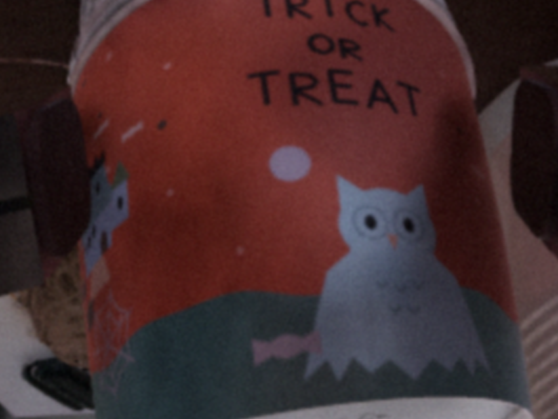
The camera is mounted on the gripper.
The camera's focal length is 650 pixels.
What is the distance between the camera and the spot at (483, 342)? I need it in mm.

150

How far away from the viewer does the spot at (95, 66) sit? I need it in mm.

209

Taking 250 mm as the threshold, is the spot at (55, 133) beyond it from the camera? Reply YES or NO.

NO

